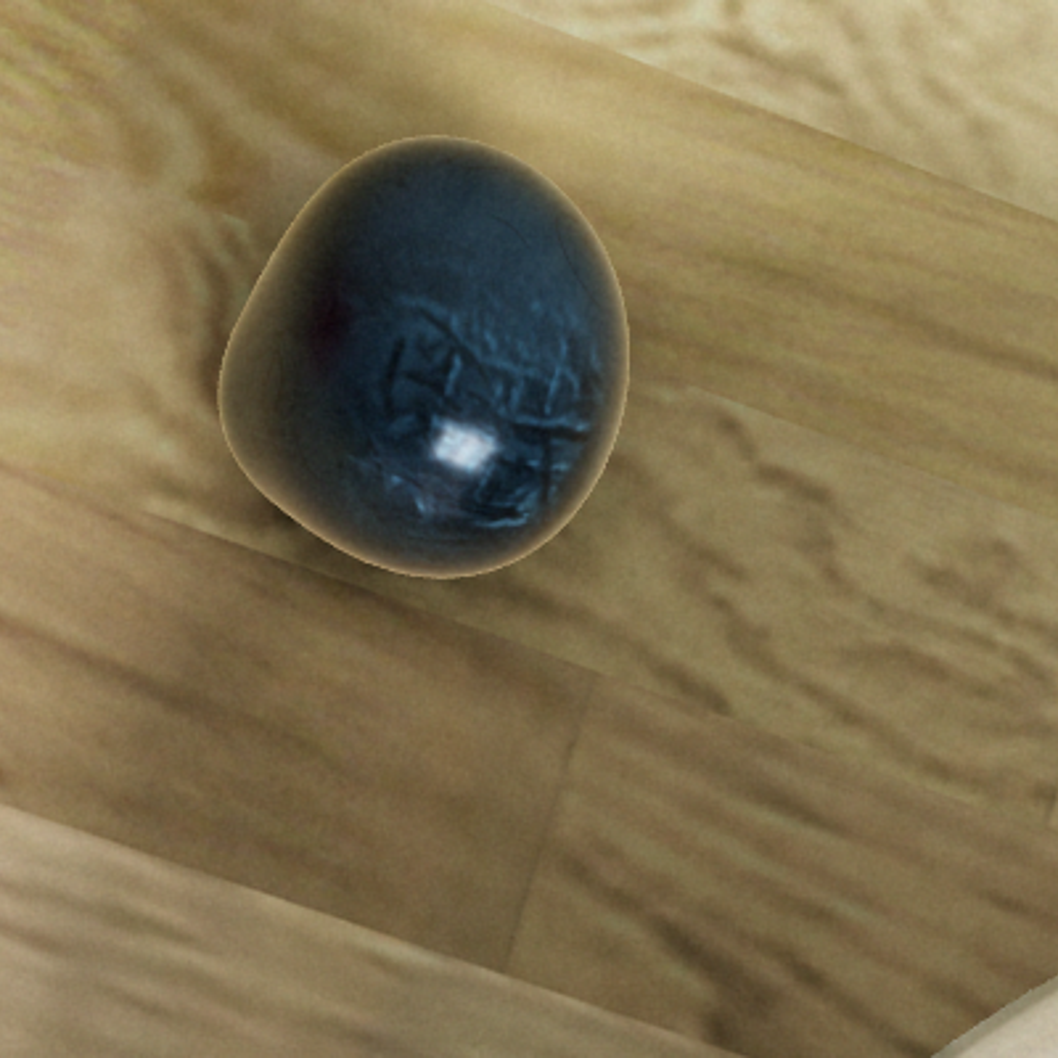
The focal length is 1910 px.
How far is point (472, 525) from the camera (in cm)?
25.7
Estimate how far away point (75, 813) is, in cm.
29.6
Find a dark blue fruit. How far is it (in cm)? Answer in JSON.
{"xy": [498, 398], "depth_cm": 25.0}
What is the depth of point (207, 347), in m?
0.308
